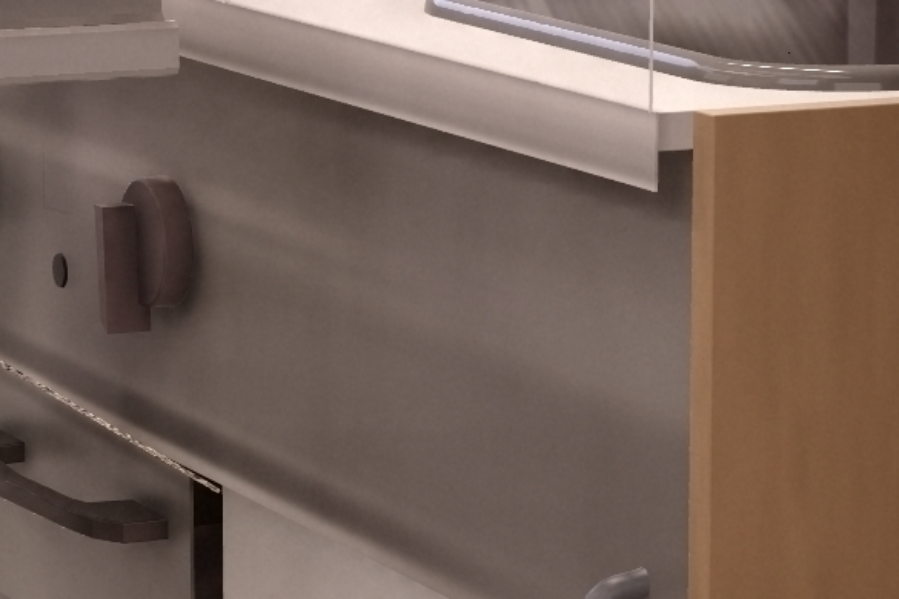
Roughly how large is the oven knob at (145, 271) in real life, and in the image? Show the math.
Real span ≈ 5.0 cm
Endpoints: (141, 178), (149, 330)
Span in the image = sqrt((149 - 141)^2 + (330 - 178)^2) = 152 px
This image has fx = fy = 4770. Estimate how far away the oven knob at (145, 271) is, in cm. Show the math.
Depth = focal length * real span / span in the image = 4770 * 5.0 / 152 = 156.9 cm
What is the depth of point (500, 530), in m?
1.309
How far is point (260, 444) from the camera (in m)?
1.463
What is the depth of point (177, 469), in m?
1.524
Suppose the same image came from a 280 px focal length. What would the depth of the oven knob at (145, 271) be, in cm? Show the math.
Depth = focal length * real span / span in the image = 280 * 5.0 / 152 = 9.2 cm
